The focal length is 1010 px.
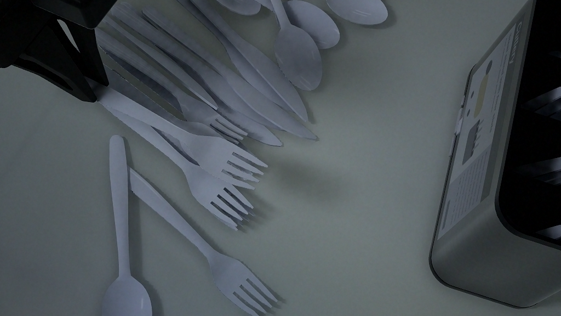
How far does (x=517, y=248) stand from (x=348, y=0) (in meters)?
0.252

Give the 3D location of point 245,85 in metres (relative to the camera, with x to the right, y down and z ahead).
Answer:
(-0.025, -0.051, 0.715)

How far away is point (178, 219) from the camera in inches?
26.23

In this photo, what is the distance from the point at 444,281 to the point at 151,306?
198 millimetres

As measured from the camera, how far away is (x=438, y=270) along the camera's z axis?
2.239ft

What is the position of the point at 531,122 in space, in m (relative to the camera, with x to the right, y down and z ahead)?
(0.159, -0.022, 0.641)

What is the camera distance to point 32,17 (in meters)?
0.570

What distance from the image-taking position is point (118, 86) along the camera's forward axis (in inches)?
27.25

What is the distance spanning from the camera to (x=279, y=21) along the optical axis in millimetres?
728

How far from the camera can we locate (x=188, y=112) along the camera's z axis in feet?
2.265

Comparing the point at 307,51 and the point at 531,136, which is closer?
the point at 531,136

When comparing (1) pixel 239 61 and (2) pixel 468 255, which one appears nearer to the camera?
(2) pixel 468 255

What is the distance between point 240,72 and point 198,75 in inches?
1.20

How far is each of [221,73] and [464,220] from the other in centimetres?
20.2

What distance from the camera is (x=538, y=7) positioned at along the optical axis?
0.630 meters

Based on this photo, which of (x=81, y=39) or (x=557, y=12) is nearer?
(x=81, y=39)

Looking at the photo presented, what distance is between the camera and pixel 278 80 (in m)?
0.720
